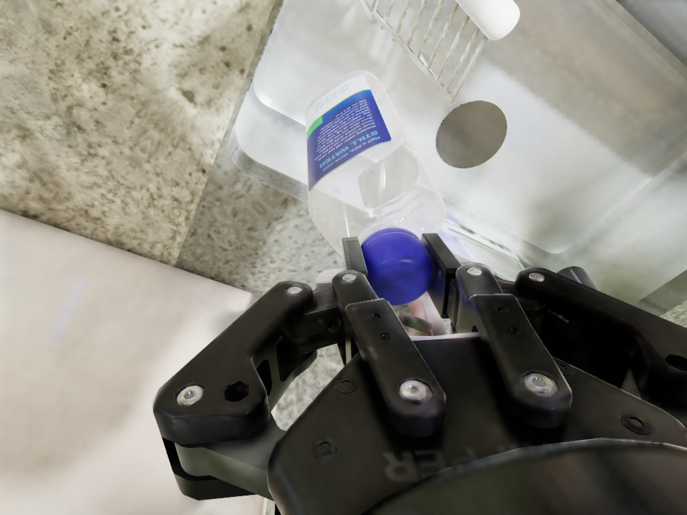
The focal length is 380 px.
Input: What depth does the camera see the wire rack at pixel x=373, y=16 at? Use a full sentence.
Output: The z-distance from the camera to the wire rack at pixel x=373, y=16 is 338 millimeters.
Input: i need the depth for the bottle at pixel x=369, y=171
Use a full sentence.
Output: The bottle at pixel x=369, y=171 lies at roughly 170 millimeters from the camera.
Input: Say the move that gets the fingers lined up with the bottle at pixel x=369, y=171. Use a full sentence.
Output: In its own frame, the gripper should go toward the bottle at pixel x=369, y=171 by 9 millimeters to the left and 36 millimeters up.
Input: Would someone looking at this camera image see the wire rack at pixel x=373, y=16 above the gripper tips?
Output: Yes.
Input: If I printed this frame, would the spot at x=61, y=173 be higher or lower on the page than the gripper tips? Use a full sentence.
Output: The spot at x=61, y=173 is higher in the frame.
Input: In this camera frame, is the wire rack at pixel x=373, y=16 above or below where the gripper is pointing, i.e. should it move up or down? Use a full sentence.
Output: To line up on the wire rack at pixel x=373, y=16, the camera view shows the gripper should go up.
